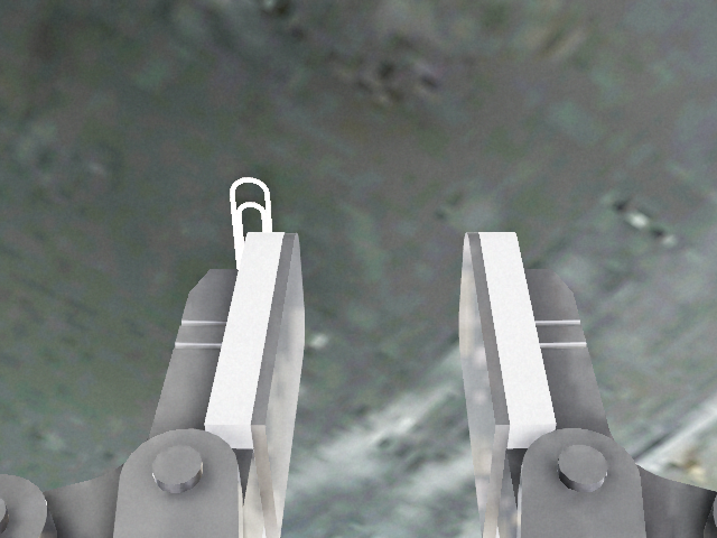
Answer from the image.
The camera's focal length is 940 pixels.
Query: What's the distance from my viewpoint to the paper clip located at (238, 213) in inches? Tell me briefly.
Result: 7.3 in or so.
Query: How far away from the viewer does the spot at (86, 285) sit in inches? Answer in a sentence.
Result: I'd estimate 7.9 in.
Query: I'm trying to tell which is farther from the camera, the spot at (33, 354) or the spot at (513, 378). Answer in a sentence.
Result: The spot at (33, 354) is further away.
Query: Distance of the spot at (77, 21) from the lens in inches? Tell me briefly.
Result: About 6.4 in.
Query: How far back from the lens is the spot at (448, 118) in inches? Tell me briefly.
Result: Maybe 6.8 in.
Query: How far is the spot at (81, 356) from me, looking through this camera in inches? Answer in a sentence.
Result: Its depth is about 8.5 in.
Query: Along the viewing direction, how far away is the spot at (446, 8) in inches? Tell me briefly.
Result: Looks like 6.3 in.
